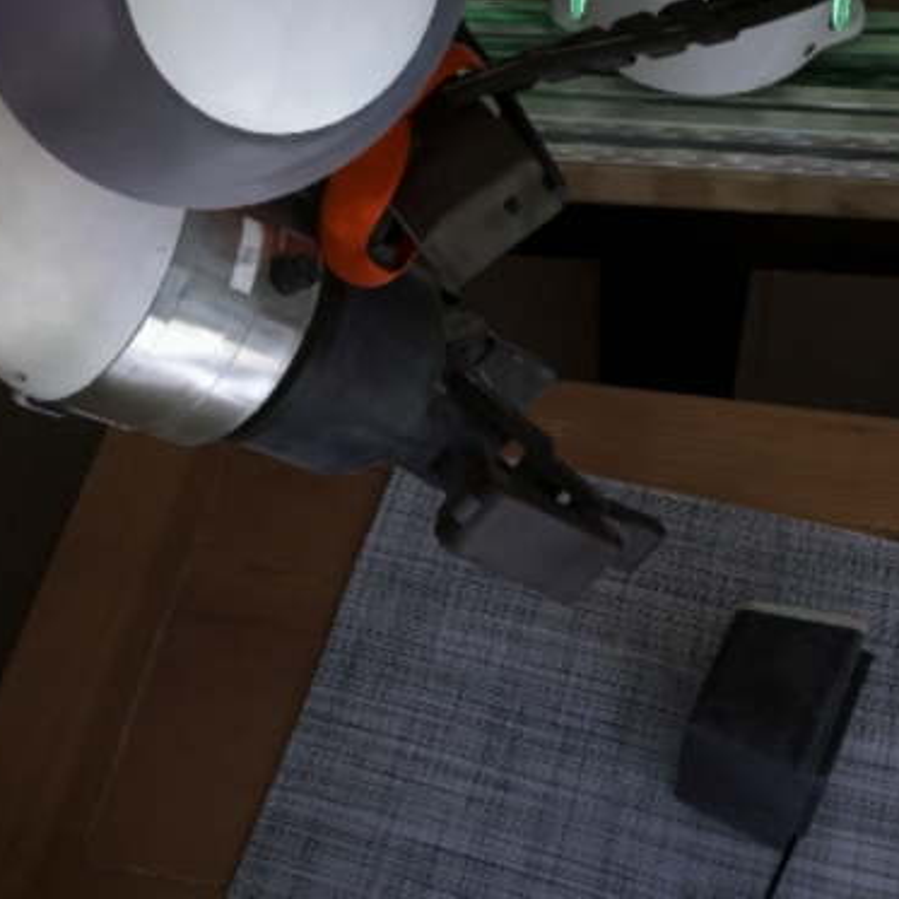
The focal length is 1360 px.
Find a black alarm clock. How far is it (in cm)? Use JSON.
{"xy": [801, 676], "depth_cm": 61.8}
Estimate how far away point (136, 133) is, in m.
0.243
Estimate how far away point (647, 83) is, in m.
0.793
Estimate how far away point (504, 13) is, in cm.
86.0
